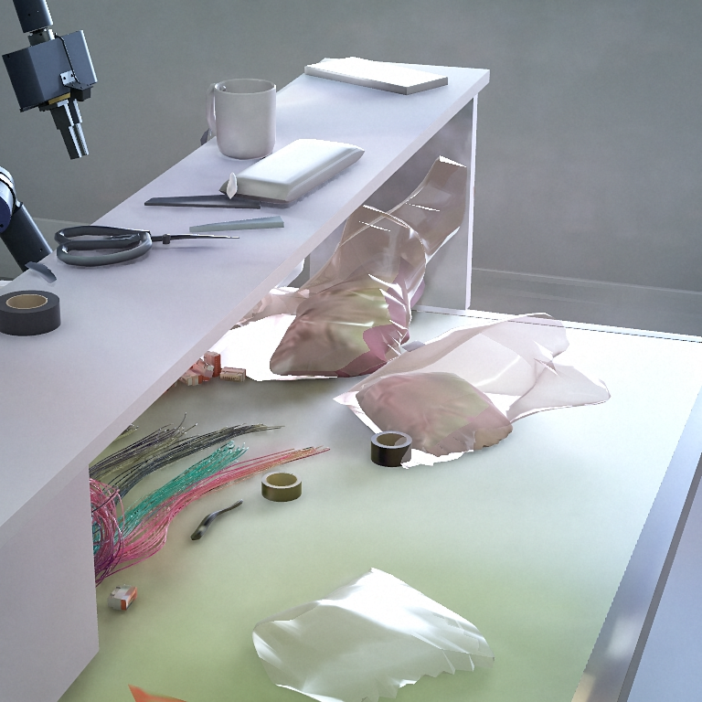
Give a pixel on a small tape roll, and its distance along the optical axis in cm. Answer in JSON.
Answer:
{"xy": [274, 483], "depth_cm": 242.3}

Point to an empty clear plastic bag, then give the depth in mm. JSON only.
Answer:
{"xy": [370, 651], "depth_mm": 2020}

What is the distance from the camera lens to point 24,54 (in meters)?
2.969

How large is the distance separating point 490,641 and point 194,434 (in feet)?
2.001

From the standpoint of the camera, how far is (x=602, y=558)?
7.440ft

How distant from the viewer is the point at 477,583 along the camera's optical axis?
2.210 meters

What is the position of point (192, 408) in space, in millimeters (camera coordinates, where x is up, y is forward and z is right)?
(-75, 2637, -207)

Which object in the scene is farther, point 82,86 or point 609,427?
point 82,86

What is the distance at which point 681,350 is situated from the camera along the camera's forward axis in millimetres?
2840

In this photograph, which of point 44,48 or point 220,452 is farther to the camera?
point 44,48

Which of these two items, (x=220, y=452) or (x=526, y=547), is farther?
(x=220, y=452)

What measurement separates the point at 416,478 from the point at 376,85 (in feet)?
1.940

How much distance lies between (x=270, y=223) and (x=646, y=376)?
0.762 metres

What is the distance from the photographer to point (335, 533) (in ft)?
7.598

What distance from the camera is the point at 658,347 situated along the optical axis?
284.8 centimetres

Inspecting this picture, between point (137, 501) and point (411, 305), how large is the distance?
25.11 inches

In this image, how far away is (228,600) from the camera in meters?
2.169

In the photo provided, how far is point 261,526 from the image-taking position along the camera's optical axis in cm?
233.1

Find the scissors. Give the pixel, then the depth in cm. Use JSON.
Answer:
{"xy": [132, 239], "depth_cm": 212.5}

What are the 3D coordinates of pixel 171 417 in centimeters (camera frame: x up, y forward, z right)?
(-8.6, 261.0, -23.2)
